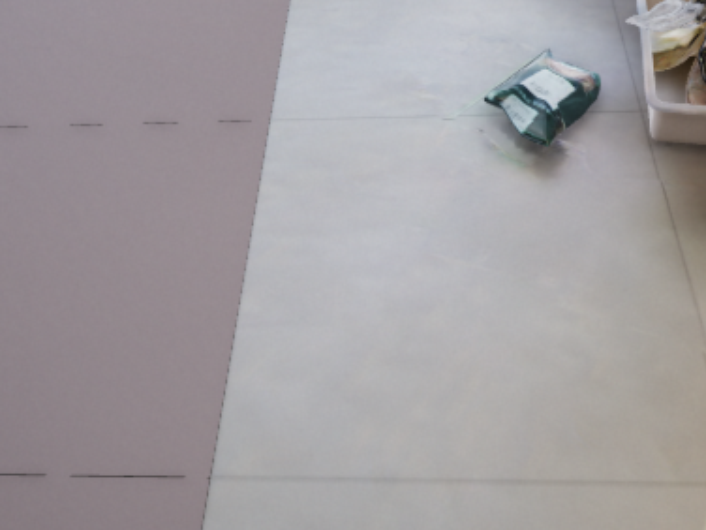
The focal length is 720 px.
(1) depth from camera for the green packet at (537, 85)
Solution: 1.51 metres.
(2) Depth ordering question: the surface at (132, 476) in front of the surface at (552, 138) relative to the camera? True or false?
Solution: True.
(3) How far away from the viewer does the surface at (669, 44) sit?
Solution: 1.48 metres.
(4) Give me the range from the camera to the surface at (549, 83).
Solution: 1.52 metres.
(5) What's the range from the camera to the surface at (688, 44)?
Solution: 1.47 metres.
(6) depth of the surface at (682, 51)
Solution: 1.49 metres.
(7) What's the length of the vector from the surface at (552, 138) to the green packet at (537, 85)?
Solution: 0.14 metres.
